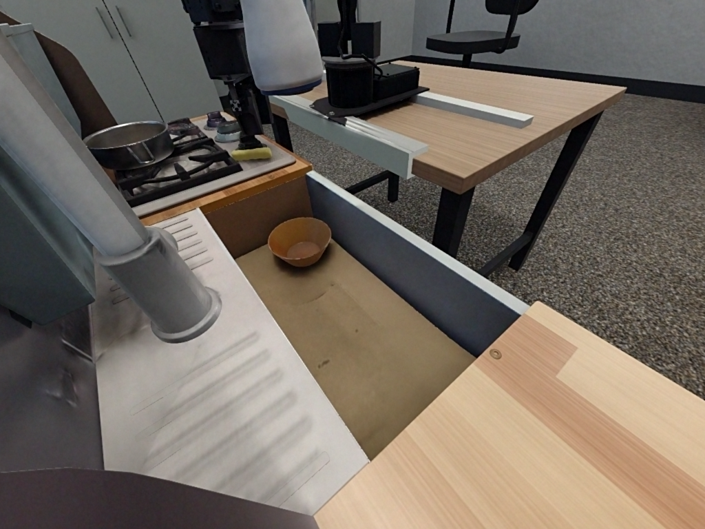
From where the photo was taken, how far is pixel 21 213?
0.123 meters

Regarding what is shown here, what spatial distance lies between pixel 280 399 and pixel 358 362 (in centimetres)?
12.8

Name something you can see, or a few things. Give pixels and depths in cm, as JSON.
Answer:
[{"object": "silver metal pot", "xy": [114, 147], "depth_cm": 31.7}, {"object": "orange bowl", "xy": [288, 244], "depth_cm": 40.3}, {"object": "yellow fry", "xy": [265, 153], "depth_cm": 38.3}, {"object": "tap spout", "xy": [56, 139], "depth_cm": 11.8}]

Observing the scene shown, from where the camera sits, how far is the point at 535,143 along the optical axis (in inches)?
16.82

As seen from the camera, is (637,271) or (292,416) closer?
(292,416)

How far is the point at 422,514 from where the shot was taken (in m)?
0.125

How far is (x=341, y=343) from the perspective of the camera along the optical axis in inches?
11.71

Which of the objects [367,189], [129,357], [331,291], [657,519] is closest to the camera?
[657,519]

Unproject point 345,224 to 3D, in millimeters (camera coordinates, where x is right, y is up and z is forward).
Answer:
(-10, 53, 371)

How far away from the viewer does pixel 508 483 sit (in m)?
0.131

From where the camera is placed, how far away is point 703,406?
0.489 ft

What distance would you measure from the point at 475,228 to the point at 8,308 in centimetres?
119.1

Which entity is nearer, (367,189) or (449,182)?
(449,182)

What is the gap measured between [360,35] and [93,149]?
42.4cm

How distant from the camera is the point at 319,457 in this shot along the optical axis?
0.143m

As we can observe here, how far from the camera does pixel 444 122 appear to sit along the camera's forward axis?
0.491 m

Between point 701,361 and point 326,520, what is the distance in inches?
41.19

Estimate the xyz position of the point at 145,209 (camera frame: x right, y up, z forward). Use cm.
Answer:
(-23.9, 6.3, 31.8)
